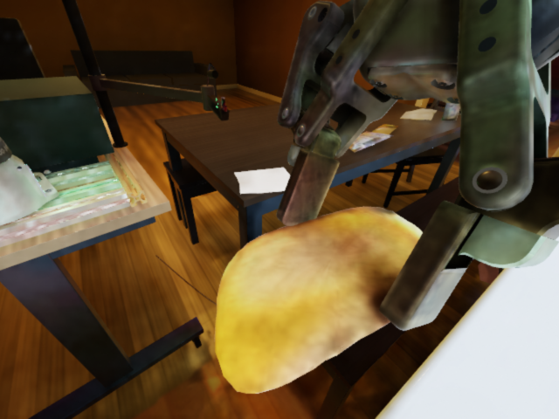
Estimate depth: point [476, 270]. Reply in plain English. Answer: 153.9 cm.
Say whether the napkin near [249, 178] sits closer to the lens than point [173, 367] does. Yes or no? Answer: yes
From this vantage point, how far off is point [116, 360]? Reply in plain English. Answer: Looks like 77.8 cm.
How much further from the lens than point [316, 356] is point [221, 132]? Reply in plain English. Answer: Roughly 112.5 cm.
